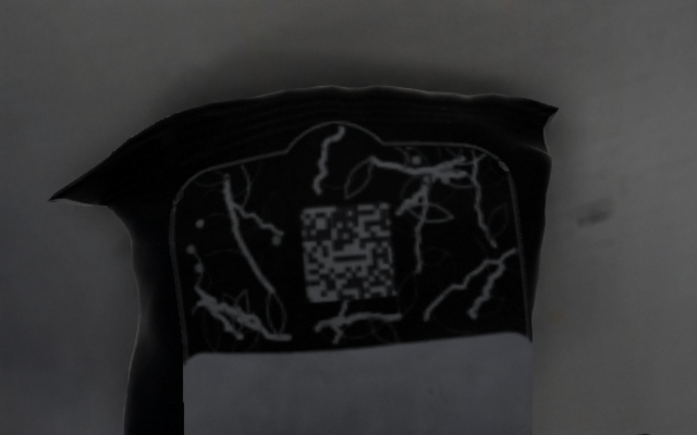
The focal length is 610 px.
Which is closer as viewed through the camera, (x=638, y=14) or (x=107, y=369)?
(x=638, y=14)

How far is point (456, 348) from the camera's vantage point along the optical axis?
90mm

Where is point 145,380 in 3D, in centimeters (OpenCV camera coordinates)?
(-3.5, 2.8, 10.4)

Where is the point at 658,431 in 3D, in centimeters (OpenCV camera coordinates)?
(7.3, 5.0, 14.3)

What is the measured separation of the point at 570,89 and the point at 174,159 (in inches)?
2.91

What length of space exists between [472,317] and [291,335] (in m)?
0.03

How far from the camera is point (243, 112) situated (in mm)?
99

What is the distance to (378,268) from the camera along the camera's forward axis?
0.09 metres

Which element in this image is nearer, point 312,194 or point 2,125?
point 312,194

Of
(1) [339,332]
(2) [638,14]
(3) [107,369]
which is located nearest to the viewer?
(1) [339,332]

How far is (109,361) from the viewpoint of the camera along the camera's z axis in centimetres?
13.5

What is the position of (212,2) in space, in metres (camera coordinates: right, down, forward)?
(-0.024, -0.039, 0.109)

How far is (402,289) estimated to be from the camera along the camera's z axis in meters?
0.09

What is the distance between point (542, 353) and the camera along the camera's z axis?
0.14m

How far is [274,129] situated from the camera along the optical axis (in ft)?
0.31

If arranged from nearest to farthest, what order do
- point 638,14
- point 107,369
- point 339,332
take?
point 339,332 < point 638,14 < point 107,369

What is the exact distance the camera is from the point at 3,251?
0.13 metres

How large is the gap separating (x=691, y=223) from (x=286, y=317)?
0.09 meters

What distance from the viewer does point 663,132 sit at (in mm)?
118

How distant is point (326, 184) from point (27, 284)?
0.08 metres

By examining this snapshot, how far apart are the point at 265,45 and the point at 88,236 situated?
0.05 metres

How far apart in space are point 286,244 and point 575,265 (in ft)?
0.23

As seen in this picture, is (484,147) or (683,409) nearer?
(484,147)
